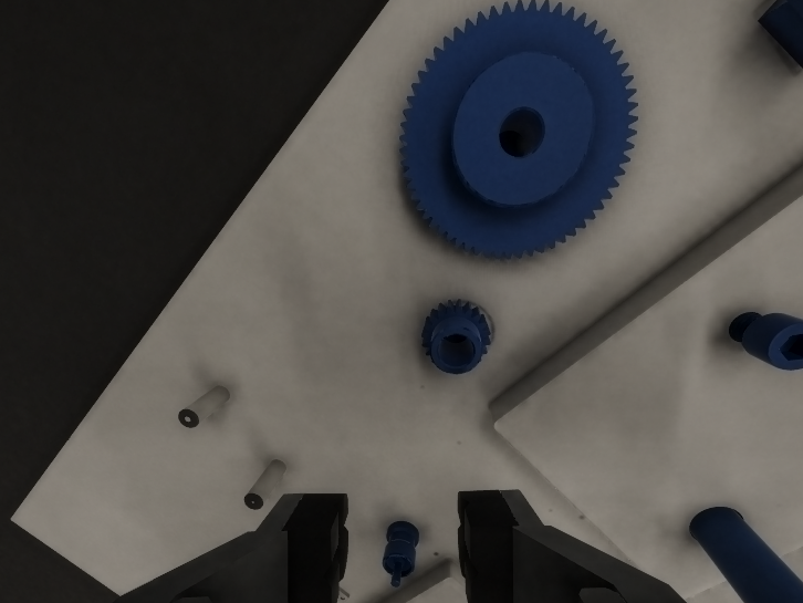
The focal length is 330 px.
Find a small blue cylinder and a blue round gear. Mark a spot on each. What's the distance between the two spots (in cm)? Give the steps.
Small blue cylinder: at (796, 344), depth ≈ 8.4 cm
Blue round gear: at (565, 91), depth ≈ 7.7 cm
Offset across the image ≈ 8.5 cm
Depth offset = 8.4 - 7.7 = 0.7 cm
Distance = √(offset across the image² + depth offset²) = √(8.5² + 0.7²) = 8.5 cm
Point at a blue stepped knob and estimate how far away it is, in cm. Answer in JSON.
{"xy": [398, 562], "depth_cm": 13.5}
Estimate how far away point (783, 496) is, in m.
0.109
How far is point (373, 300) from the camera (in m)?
0.118
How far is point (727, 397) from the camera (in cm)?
10.1
